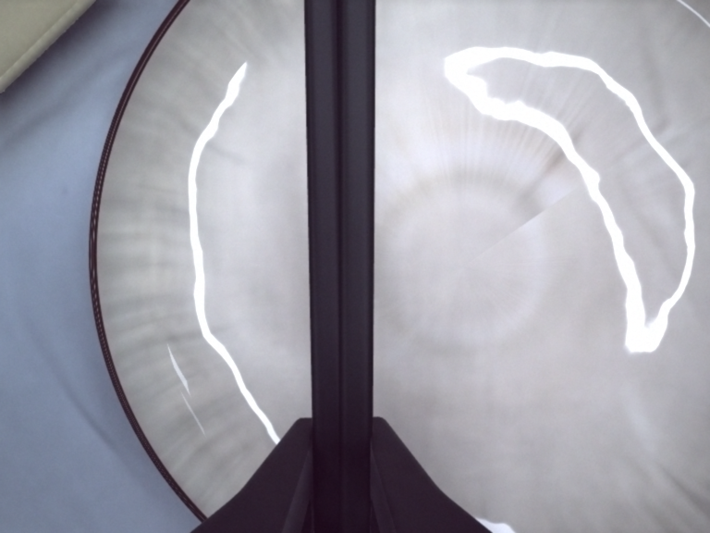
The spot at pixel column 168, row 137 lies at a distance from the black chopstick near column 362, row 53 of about 3.0 in.
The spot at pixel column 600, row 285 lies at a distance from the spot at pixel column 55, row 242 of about 6.0 in.
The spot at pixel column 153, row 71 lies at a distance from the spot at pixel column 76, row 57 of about 1.8 in.
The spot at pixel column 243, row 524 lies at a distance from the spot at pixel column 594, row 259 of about 4.6 in.
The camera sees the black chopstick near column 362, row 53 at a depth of 3.4 in.
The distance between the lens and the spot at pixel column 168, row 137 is 5.8 in.
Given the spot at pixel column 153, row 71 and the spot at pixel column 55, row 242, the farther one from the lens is the spot at pixel column 55, row 242.
